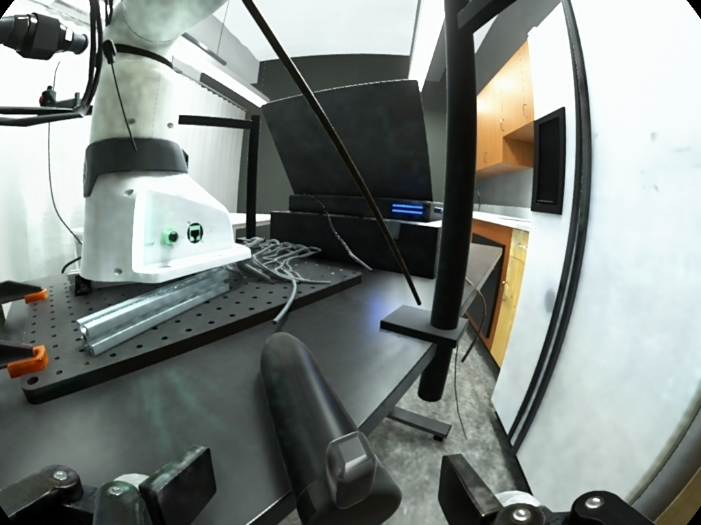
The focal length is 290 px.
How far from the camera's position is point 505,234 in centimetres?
151.8

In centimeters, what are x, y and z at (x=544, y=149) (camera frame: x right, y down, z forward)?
(69.0, -40.3, 83.5)

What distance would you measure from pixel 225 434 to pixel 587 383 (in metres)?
0.82

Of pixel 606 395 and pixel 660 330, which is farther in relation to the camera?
pixel 606 395

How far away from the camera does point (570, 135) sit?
0.67m

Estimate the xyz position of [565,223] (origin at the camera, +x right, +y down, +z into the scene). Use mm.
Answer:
(661, -121, 731)

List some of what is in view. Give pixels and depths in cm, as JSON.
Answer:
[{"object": "black cylinder", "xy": [334, 495], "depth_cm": 7.3}]

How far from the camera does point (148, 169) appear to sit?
232 mm

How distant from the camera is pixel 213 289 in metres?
0.32

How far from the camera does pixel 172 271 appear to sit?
0.812ft

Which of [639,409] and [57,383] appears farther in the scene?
[639,409]

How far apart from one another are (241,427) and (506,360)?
1.22 metres

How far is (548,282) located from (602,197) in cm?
36.0

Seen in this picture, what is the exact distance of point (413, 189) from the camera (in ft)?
1.79

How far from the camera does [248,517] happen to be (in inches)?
3.52

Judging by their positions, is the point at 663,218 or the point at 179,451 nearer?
the point at 179,451

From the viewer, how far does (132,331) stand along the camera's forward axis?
0.662 ft

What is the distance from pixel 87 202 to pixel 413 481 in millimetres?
1157
